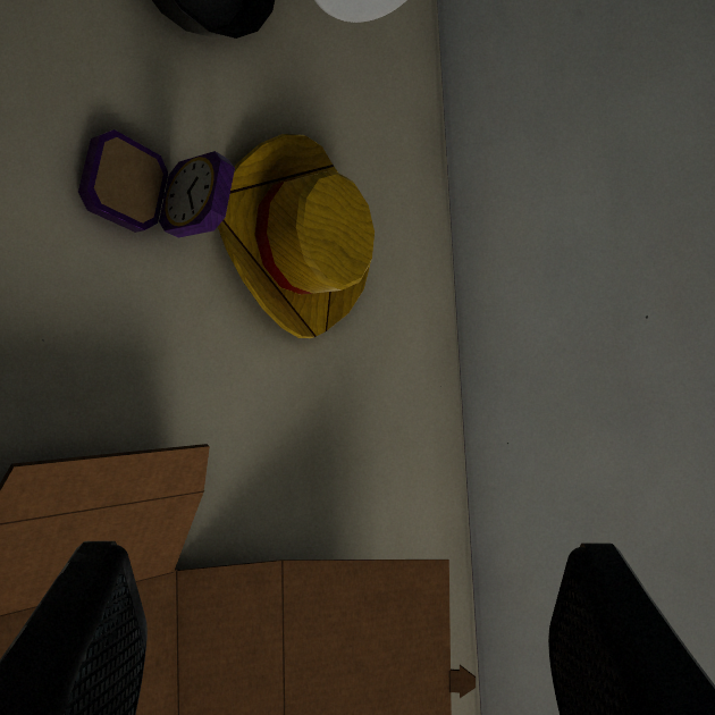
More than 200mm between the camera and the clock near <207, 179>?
Yes
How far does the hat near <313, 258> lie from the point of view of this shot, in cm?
The hat near <313, 258> sits about 46.8cm away.
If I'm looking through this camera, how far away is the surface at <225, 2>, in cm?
It's about 47.0cm away.
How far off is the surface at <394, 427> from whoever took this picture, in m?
0.598m or so.
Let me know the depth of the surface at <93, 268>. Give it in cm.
It's roughly 40.0cm from the lens.
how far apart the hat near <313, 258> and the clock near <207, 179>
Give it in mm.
Around 90mm, point to point.
